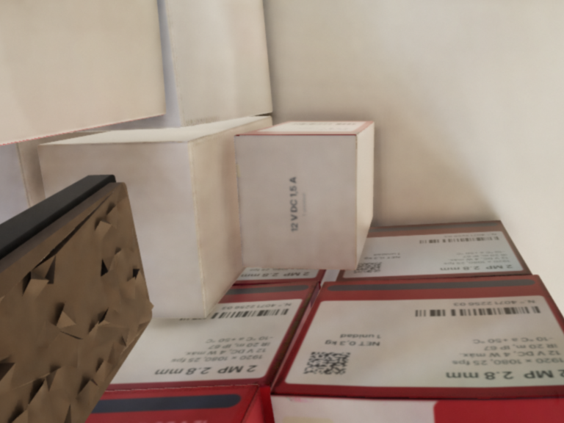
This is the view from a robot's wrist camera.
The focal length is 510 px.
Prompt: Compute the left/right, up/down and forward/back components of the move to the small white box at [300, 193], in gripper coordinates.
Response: left: 2.6 cm, down: 4.1 cm and forward: 14.0 cm

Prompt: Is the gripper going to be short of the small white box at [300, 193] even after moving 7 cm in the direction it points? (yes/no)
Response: yes

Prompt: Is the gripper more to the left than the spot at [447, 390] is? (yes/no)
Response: yes

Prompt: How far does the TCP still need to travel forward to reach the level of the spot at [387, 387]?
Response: around 5.1 cm

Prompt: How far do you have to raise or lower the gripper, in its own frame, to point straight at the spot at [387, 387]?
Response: down: 7.2 cm

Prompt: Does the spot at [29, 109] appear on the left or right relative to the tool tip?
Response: left

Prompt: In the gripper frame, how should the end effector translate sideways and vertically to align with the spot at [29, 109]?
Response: left: 8.1 cm and up: 1.4 cm

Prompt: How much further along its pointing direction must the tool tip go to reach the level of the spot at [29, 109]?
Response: around 4.9 cm

